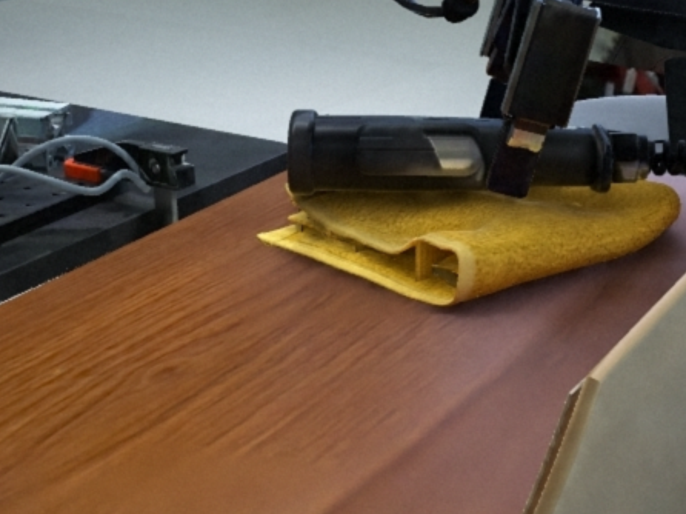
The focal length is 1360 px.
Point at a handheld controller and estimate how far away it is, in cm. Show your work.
Pixel: (439, 140)
Edges: (395, 115), (395, 191)
Apparent span = 191 − 115 = 76 px
Actual span ≈ 4.1 cm
Depth = focal length × actual span ÷ apparent span = 1360 × 4.1 ÷ 76 = 73.4 cm
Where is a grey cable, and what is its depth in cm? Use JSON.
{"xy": [99, 142], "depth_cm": 91.9}
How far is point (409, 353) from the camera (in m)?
0.609
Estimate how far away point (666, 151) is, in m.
0.726
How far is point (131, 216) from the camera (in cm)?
91.5
